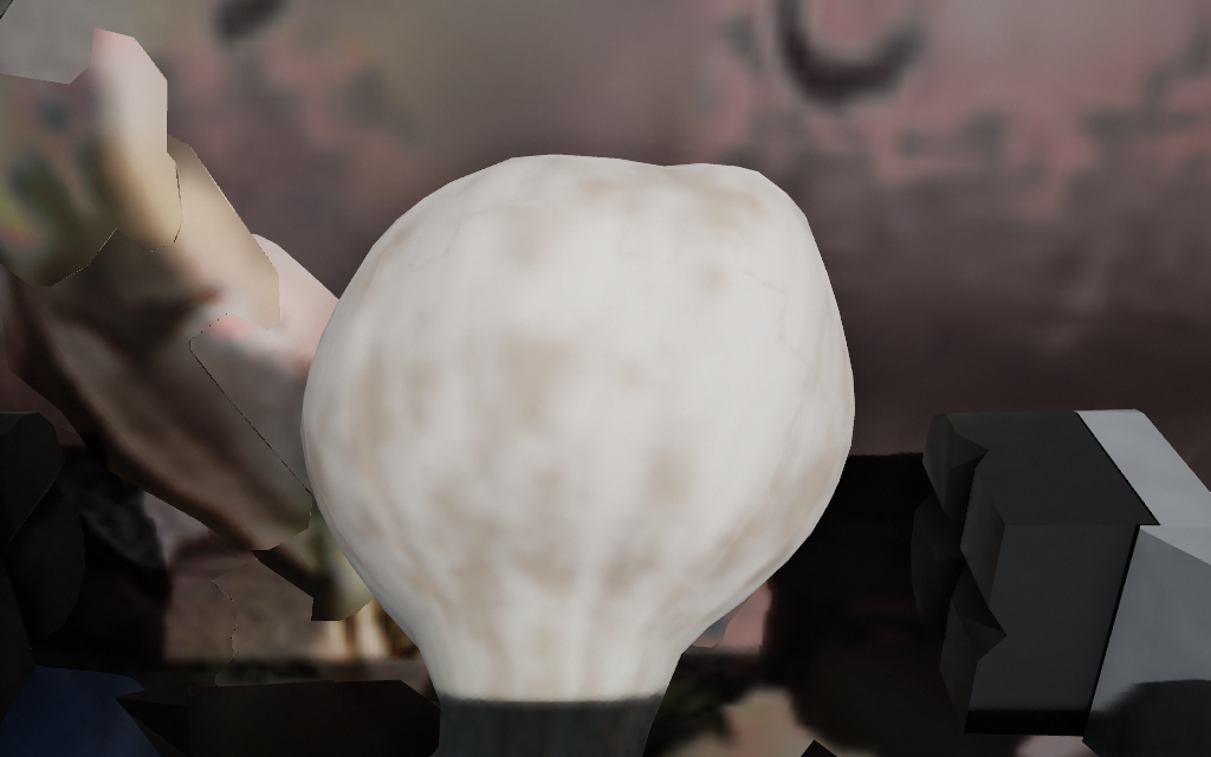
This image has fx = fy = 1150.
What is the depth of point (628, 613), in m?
0.084
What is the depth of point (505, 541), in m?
0.081
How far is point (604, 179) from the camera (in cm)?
7.8
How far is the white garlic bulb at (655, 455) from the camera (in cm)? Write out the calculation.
Real size: about 4.1 cm
Endpoints: (304, 455), (847, 455)
Size in pixels = 847 - 304 = 543 px
Depth = focal length * real size / size in pixels = 1150 * 4.1 / 543 = 8.7 cm
